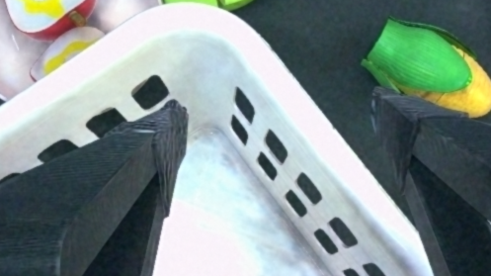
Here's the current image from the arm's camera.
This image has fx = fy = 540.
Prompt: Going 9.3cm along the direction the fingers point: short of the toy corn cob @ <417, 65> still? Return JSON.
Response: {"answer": true}

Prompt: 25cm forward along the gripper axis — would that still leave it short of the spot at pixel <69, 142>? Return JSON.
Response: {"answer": false}

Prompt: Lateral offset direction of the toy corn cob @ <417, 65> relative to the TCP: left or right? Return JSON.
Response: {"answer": "right"}

